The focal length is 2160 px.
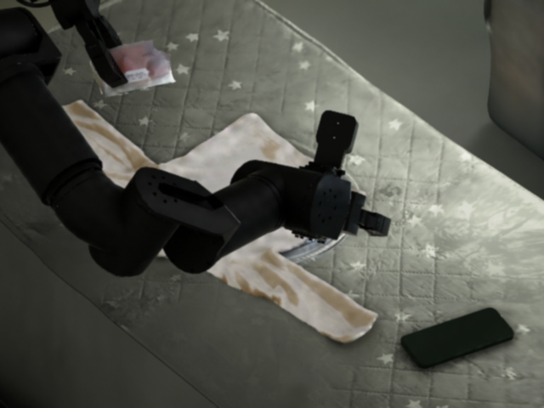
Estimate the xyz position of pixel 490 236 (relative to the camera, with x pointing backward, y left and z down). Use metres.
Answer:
(-3.260, -0.331, 0.049)

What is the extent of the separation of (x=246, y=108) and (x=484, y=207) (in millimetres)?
437

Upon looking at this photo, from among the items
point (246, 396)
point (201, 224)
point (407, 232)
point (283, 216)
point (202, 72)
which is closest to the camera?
point (201, 224)

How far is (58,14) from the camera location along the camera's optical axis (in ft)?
10.80

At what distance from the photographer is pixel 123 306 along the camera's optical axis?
311.7 cm

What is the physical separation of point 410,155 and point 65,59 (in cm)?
60.7

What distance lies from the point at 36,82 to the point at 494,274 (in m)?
0.92

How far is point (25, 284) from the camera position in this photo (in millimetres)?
3292

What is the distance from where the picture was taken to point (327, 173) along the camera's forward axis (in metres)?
2.77

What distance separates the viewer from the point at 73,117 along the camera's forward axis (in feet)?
11.29

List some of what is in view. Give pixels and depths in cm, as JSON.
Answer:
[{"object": "crumpled plastic packet", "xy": [139, 67], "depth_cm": 339.0}, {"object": "dark green phone", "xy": [467, 337], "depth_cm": 307.2}]

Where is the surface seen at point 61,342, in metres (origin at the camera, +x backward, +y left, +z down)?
(-3.264, 0.319, 0.211)

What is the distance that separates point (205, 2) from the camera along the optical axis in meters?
3.71

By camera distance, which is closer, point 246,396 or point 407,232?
point 246,396

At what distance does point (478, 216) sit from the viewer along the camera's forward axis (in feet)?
10.81

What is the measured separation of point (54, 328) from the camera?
10.713ft

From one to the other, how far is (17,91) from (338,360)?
0.74 meters

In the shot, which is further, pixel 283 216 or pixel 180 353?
pixel 180 353
